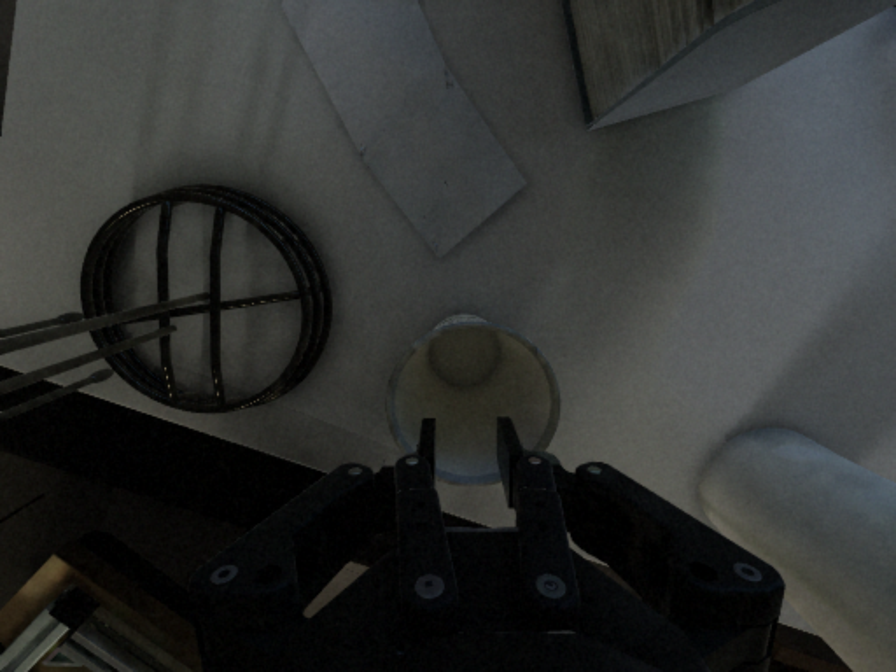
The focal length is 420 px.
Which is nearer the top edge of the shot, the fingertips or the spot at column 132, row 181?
the spot at column 132, row 181
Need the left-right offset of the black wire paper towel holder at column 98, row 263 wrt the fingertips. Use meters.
0.251 left
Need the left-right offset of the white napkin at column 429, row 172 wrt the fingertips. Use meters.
0.022 left
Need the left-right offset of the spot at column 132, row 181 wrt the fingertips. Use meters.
0.233 left
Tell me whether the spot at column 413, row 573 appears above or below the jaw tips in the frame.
below
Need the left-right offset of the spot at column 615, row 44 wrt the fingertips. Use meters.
0.082 right
